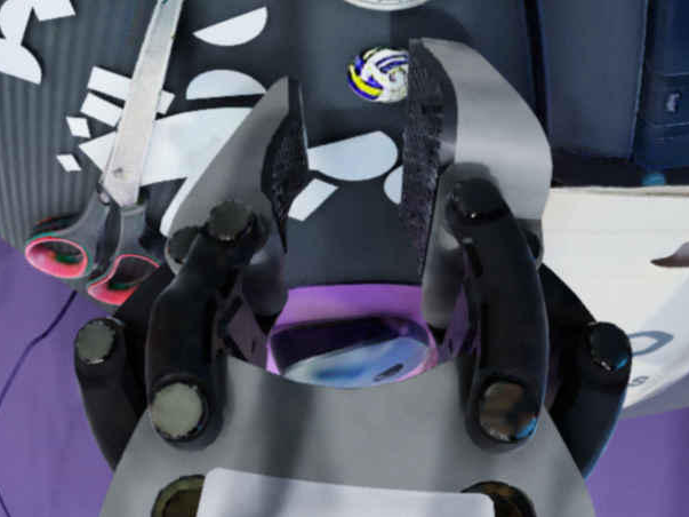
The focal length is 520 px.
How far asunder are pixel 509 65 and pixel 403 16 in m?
0.03

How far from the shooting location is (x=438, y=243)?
8.8cm

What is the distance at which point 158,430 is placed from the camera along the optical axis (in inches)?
2.47

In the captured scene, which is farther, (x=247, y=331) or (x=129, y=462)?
(x=247, y=331)

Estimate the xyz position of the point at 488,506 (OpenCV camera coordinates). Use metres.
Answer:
(0.019, 0.033, 0.063)

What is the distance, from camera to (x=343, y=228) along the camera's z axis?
0.20 metres

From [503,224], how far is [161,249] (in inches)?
6.32

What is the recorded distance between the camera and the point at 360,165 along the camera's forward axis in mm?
162

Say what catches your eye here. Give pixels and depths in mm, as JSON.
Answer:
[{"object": "round volleyball sticker", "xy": [374, 70], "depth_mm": 128}]

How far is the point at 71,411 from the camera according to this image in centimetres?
101.7

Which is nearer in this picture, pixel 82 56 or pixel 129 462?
pixel 129 462

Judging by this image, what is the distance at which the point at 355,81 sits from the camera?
0.13 m

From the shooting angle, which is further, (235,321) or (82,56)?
(82,56)

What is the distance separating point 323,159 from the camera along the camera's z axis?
160 millimetres

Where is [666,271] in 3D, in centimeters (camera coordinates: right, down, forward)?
(11.9, 0.7, 16.9)

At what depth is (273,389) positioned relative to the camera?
0.07 meters

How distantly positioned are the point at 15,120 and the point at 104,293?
0.12m

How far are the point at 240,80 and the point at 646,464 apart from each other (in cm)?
80.2
